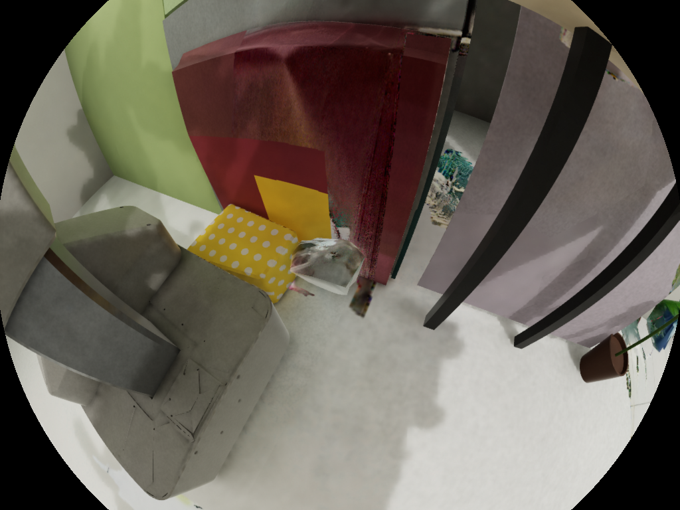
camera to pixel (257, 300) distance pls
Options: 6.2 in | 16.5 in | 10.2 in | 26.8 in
16.5 in
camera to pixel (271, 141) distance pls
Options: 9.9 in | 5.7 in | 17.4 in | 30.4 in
17.4 in
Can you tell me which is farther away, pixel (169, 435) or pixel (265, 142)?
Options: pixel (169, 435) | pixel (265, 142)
pixel (265, 142)
